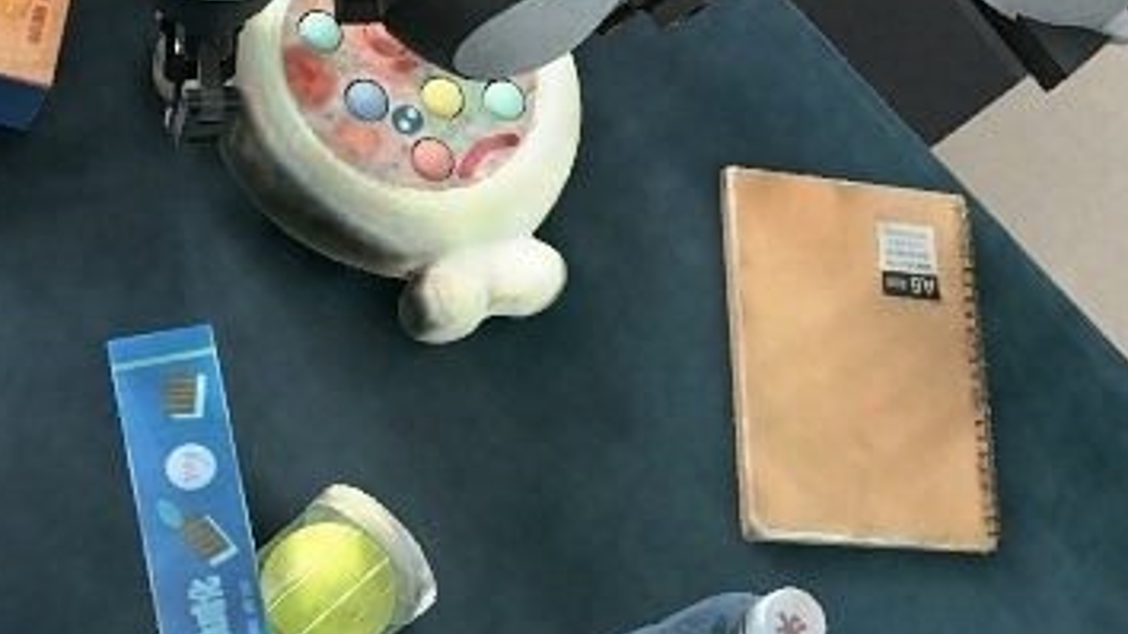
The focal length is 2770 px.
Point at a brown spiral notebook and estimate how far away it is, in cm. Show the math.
Location: (820, 294)
Edge pixels: (850, 181), (873, 547)
Apparent size = √((873 − 850)² + (547 − 181)²) = 367 px
True size ≈ 20.9 cm
Depth = focal length × true size / apparent size = 2770 × 20.9 / 367 = 157.7 cm
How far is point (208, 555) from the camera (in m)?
1.217
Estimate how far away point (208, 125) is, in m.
1.284
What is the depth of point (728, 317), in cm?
149.1
